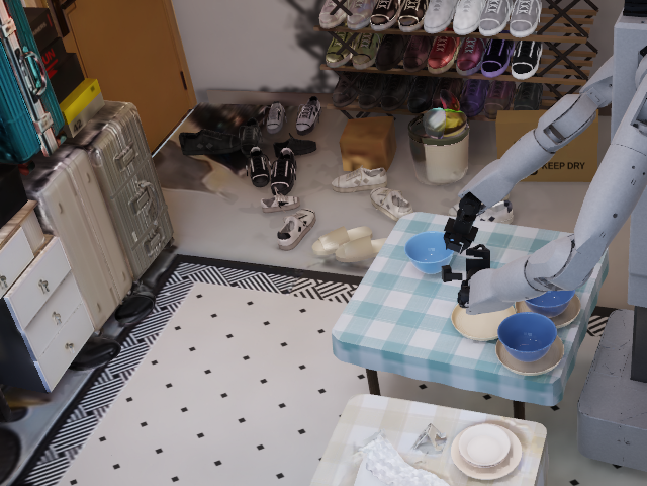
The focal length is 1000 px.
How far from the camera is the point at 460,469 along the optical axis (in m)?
2.768

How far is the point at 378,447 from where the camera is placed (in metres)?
2.765

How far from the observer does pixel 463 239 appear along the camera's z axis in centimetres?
320.1

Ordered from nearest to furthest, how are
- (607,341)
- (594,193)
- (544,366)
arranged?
(594,193)
(544,366)
(607,341)

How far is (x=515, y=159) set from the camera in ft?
9.689

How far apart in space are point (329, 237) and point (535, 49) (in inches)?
47.14

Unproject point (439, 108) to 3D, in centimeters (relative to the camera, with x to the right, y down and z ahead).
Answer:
(50.6, -58.5, 438.5)

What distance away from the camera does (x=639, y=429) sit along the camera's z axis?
2947 millimetres

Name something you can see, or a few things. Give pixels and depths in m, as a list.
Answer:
- grey stand (429, 447): 2.871 m
- bin (444, 153): 4.341 m
- large plate (487, 472): 2.769 m
- brown carton (364, 148): 4.558 m

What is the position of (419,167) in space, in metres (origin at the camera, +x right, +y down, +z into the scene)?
(0.425, -0.335, 4.460)

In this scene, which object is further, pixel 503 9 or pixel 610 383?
pixel 503 9

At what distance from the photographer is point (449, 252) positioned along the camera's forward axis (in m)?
3.350

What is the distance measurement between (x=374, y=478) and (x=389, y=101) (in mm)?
2297

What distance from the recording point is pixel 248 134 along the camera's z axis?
4.949 metres

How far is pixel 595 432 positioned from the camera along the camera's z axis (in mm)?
3035

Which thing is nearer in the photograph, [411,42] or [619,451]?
[619,451]

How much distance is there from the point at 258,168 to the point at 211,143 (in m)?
0.367

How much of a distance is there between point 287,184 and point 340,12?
0.804 metres
